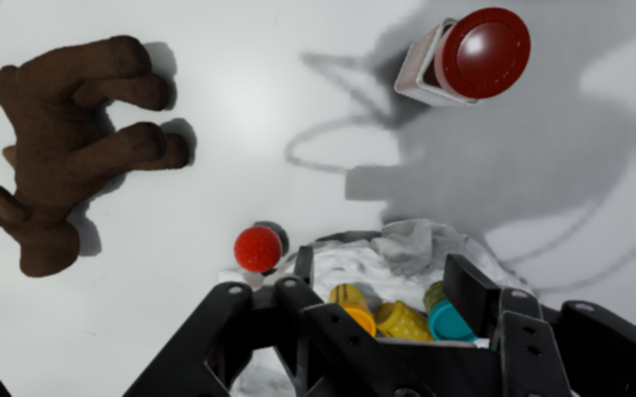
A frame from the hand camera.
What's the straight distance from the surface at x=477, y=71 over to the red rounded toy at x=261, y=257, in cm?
21.3
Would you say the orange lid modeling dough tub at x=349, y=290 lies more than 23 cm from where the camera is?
Yes.
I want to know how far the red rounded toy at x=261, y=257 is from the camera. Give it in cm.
26.5
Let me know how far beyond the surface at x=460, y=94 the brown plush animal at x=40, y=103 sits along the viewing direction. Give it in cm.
6.6
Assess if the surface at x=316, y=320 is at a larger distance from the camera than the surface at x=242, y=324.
No.
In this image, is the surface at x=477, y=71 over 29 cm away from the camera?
No.
